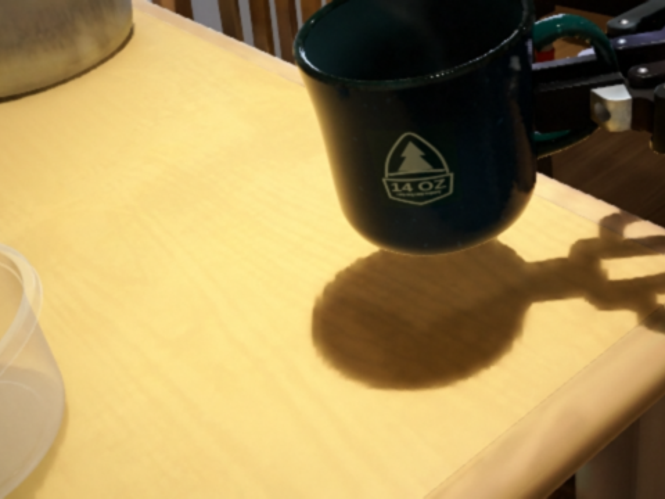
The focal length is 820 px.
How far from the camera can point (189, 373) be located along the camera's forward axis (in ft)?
1.38

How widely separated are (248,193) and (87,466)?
0.22 m

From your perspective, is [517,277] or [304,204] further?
[304,204]

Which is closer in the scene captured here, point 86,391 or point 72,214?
point 86,391

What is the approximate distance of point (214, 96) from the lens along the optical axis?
676 millimetres

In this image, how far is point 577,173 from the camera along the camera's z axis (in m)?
1.83

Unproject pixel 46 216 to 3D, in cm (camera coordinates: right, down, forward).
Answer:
(-19.9, -2.3, 57.4)

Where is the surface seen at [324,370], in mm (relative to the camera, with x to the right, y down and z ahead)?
(-4, 59, 405)

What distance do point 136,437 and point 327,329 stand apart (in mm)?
109

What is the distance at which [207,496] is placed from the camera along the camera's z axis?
1.175 ft

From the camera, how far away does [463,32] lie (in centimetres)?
39.3

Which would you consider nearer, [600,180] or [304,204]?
[304,204]

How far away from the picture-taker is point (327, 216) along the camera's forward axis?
20.01 inches

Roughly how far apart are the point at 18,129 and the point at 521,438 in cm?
52.3

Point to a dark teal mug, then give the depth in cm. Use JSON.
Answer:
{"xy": [395, 106], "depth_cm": 32.0}

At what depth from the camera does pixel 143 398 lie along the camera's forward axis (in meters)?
0.41

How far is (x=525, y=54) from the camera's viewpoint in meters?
0.33

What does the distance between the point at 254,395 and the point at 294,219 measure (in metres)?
0.14
